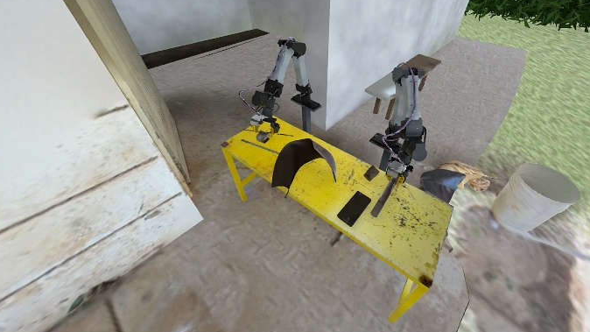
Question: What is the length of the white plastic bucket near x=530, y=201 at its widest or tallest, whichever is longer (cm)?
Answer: Probably 48.7 centimeters.

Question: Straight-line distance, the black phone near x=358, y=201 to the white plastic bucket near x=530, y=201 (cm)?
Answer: They're about 131.6 centimeters apart.

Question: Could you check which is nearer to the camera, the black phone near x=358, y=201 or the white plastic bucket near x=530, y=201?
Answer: The black phone, it seems.

